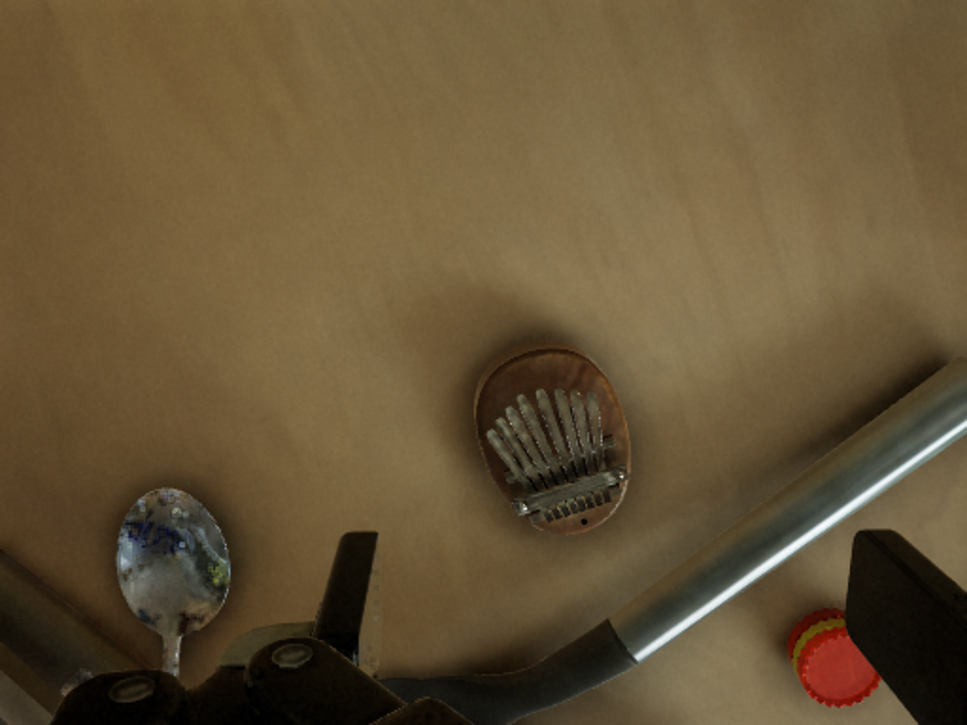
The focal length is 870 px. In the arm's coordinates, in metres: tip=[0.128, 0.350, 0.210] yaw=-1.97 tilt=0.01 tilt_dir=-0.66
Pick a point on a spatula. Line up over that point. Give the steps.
Spatula: at (926, 433)
Going straight down, the gripper lands at: (540, 379)
Gap right in the picture ≈ 0.131 m
Gap up in the picture ≈ -0.017 m
Picture right, in the arm's axes = (cos(yaw), sin(yaw)) = (cos(-1.97), sin(-1.97)) = (-0.389, -0.921)
Picture up, in the arm's axes = (-sin(yaw), cos(yaw)) = (0.921, -0.389)
Move = gap right · picture right + gap up · picture up = 0.131 · (-0.389, -0.921) + (-0.017) · (0.921, -0.389) = (-0.067, -0.114) m
Target = tip + move = (0.128, 0.350) + (-0.067, -0.114) = (0.061, 0.236) m
Length of the move = √((-0.067)² + (-0.114)²) = 0.132 m
Lined up to begin with (within 0.02 m)? 0.132 ≥ 0.02, so no
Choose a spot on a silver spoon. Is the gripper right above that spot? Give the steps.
Silver spoon: at (169, 571)
Going straight down, the gripper lands at: (540, 379)
Gap right in the picture ≈ -0.136 m
Gap up in the picture ≈ -0.078 m
Picture right, in the arm's axes = (cos(yaw), sin(yaw)) = (cos(-1.97), sin(-1.97)) = (-0.389, -0.921)
Picture up, in the arm's axes = (-sin(yaw), cos(yaw)) = (0.921, -0.389)
Move = gap right · picture right + gap up · picture up = -0.136 · (-0.389, -0.921) + (-0.078) · (0.921, -0.389) = (-0.019, 0.156) m
Target = tip + move = (0.128, 0.350) + (-0.019, 0.156) = (0.109, 0.506) m
Length of the move = √((-0.019)² + 0.156²) = 0.157 m
Lined up (within 0.02 m)? 0.157 ≥ 0.02, so no
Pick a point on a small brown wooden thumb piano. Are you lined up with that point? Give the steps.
Small brown wooden thumb piano: at (565, 488)
Going straight down, the gripper lands at: (540, 379)
Gap right in the picture ≈ 0.008 m
Gap up in the picture ≈ -0.038 m
Picture right, in the arm's axes = (cos(yaw), sin(yaw)) = (cos(-1.97), sin(-1.97)) = (-0.389, -0.921)
Picture up, in the arm's axes = (-sin(yaw), cos(yaw)) = (0.921, -0.389)
Move = gap right · picture right + gap up · picture up = 0.008 · (-0.389, -0.921) + (-0.038) · (0.921, -0.389) = (-0.038, 0.007) m
Target = tip + move = (0.128, 0.350) + (-0.038, 0.007) = (0.090, 0.357) m
Length of the move = √((-0.038)² + 0.007²) = 0.039 m
Lined up (within 0.02 m)? 0.039 ≥ 0.02, so no
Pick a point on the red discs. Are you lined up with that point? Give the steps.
Red discs: at (837, 612)
Going straight down, the gripper lands at: (540, 379)
Gap right in the picture ≈ 0.118 m
Gap up in the picture ≈ -0.096 m
Picture right, in the arm's axes = (cos(yaw), sin(yaw)) = (cos(-1.97), sin(-1.97)) = (-0.389, -0.921)
Picture up, in the arm's axes = (-sin(yaw), cos(yaw)) = (0.921, -0.389)
Move = gap right · picture right + gap up · picture up = 0.118 · (-0.389, -0.921) + (-0.096) · (0.921, -0.389) = (-0.134, -0.071) m
Target = tip + move = (0.128, 0.350) + (-0.134, -0.071) = (-0.006, 0.279) m
Length of the move = √((-0.134)² + (-0.071)²) = 0.152 m
Lined up (within 0.02 m)? 0.152 ≥ 0.02, so no
